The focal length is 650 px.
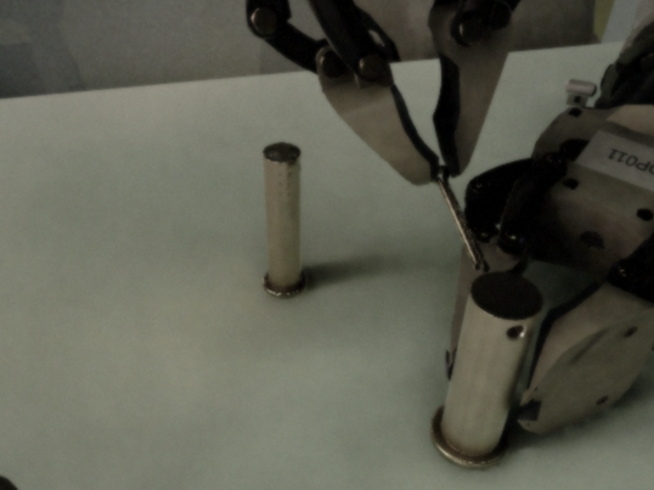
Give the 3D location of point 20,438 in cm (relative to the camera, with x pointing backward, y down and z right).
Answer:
(-20.9, 6.3, -9.9)

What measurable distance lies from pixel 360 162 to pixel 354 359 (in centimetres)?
13.3

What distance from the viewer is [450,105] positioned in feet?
0.675

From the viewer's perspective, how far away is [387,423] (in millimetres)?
216

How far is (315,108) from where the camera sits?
382 mm

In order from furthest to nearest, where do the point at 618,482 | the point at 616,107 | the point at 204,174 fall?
the point at 204,174 > the point at 616,107 > the point at 618,482

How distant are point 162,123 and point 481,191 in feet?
0.662

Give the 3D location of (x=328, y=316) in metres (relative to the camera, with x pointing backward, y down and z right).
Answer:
(-0.254, 0.028, 0.001)

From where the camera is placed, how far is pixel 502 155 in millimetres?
349

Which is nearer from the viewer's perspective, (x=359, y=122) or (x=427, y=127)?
(x=359, y=122)

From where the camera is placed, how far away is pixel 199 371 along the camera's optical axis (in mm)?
232

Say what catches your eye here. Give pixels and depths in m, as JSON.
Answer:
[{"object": "silver metal pin", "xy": [475, 381], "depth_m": 0.183}, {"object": "silver cotter pin", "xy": [473, 257], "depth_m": 0.190}]

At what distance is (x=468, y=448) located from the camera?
0.661ft

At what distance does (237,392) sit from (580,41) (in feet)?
1.564

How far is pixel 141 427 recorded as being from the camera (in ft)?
0.700

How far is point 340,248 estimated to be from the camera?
286 millimetres

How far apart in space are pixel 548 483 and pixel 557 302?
0.085 meters

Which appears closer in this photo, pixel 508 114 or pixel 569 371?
pixel 569 371
